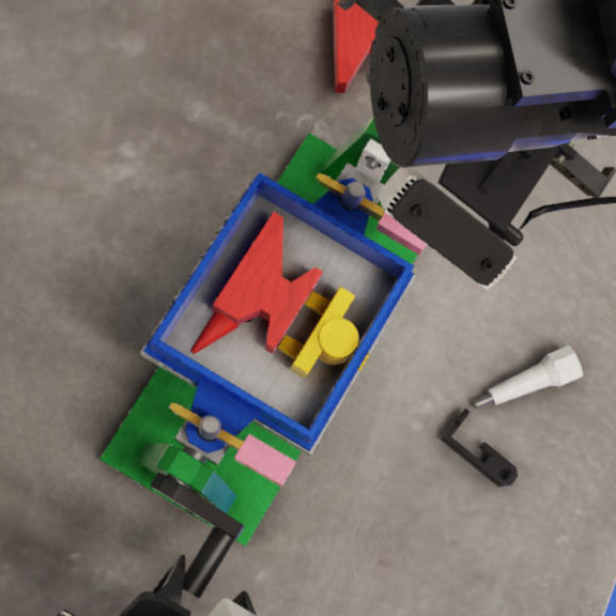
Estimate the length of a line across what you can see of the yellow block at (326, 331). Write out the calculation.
Real span ≈ 5.5 cm
Endpoints: (299, 376), (351, 293)
Apparent span = sqrt((351 - 299)^2 + (376 - 293)^2) = 98 px
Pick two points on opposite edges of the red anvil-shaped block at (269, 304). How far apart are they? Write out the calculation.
Real span ≈ 4.3 cm
Endpoints: (228, 279), (294, 320)
Apparent span = sqrt((294 - 228)^2 + (320 - 279)^2) = 78 px
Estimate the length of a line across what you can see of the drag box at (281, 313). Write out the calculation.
Real span ≈ 10.4 cm
Endpoints: (198, 265), (362, 361)
Apparent span = sqrt((362 - 198)^2 + (361 - 265)^2) = 190 px
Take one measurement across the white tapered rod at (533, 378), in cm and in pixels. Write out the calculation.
Real span ≈ 7.4 cm
Endpoints: (472, 405), (578, 359)
Apparent span = sqrt((578 - 472)^2 + (405 - 359)^2) = 116 px
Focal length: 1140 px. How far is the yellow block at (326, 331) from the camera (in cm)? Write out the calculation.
Depth = focal length * real span / apparent span = 1140 * 5.5 / 98 = 64.0 cm
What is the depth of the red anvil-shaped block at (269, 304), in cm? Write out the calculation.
Depth = focal length * real span / apparent span = 1140 * 4.3 / 78 = 62.8 cm
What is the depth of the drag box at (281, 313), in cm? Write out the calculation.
Depth = focal length * real span / apparent span = 1140 * 10.4 / 190 = 62.4 cm
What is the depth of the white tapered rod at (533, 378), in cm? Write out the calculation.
Depth = focal length * real span / apparent span = 1140 * 7.4 / 116 = 72.7 cm
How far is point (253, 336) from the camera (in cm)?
64.4
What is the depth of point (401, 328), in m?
0.747
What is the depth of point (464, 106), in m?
0.430
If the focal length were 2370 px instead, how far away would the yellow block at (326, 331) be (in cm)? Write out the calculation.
Depth = focal length * real span / apparent span = 2370 * 5.5 / 98 = 133.0 cm
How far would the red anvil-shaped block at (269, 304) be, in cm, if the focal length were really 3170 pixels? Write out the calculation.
Depth = focal length * real span / apparent span = 3170 * 4.3 / 78 = 174.8 cm
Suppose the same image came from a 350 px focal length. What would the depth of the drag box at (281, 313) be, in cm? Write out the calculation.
Depth = focal length * real span / apparent span = 350 * 10.4 / 190 = 19.2 cm
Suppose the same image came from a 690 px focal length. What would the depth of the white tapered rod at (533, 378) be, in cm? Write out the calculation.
Depth = focal length * real span / apparent span = 690 * 7.4 / 116 = 44.0 cm
